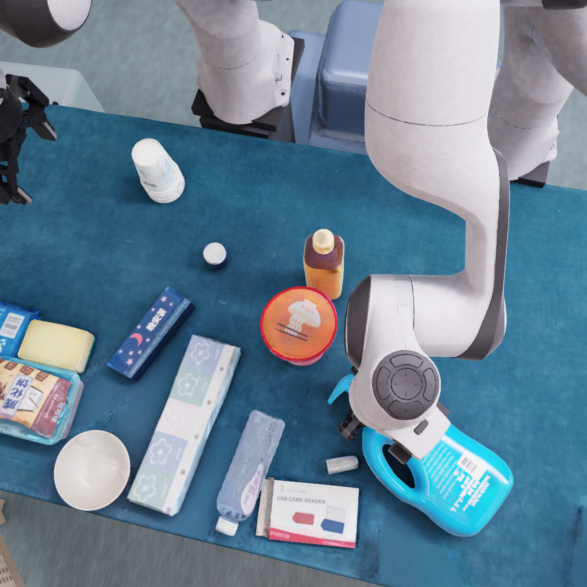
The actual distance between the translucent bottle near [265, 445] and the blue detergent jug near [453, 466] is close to 28.0 centimeters.
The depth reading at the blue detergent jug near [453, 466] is 87.7 centimeters.
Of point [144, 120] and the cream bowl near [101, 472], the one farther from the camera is point [144, 120].
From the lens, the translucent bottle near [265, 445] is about 92.2 centimeters away.
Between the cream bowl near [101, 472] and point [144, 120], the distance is 66.3 centimeters.
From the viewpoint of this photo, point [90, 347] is 103.7 centimeters away.
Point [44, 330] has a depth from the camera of 102.9 centimeters.
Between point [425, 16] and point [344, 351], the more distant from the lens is point [344, 351].
